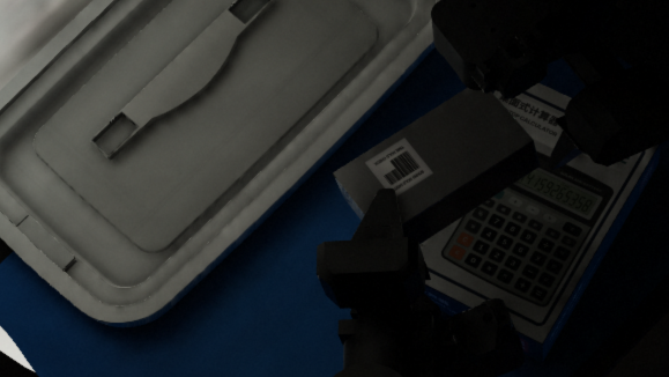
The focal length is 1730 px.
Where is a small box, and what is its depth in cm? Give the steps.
Pixel: (443, 157)
Endpoints: (410, 124), (467, 213)
Span in pixels = √((467 - 410)² + (213 - 124)²) = 106 px
Real span ≈ 7.1 cm
Distance = focal length × real span / span in pixels = 1730 × 7.1 / 106 = 115.9 cm
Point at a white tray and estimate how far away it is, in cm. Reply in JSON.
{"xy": [232, 97], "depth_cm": 134.1}
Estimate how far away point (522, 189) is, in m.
1.237
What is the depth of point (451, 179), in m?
1.130
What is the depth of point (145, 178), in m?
1.326
